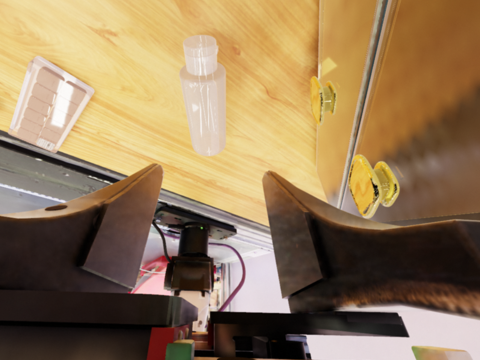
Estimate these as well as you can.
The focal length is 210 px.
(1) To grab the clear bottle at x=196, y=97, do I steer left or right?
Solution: Going by the photo, left.
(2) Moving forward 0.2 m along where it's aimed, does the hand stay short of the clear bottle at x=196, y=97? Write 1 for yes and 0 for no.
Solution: 0
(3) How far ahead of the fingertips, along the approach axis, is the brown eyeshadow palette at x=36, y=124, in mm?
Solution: Roughly 89 mm.
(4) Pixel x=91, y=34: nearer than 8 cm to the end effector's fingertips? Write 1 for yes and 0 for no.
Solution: 0
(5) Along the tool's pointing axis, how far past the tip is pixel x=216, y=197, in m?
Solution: 0.10 m forward.
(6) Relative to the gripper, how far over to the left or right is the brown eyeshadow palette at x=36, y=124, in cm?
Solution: Maybe 20 cm to the left.
